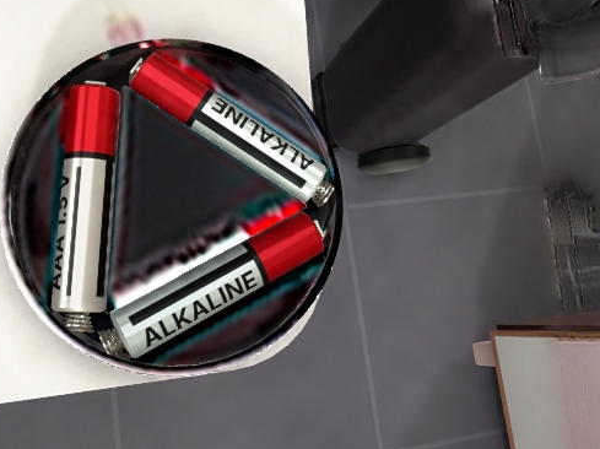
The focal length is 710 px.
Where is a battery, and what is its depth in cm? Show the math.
Position in the image: (270, 145)
Opposite edges: (137, 67), (317, 187)
Apparent span = sqrt((317 - 137)**2 + (187 - 67)**2) = 216 px
Physical span ~ 4.3 cm
Depth = focal length * physical span / apparent span = 710 * 4.3 / 216 = 14.1 cm
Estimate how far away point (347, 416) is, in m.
1.262
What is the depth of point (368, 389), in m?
1.283
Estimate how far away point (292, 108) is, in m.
0.151
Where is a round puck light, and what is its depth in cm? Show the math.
Position in the image: (169, 216)
Opposite edges: (171, 38), (171, 376)
Apparent span = 376 - 38 = 338 px
Physical span ~ 6.7 cm
Depth = focal length * physical span / apparent span = 710 * 6.7 / 338 = 14.1 cm
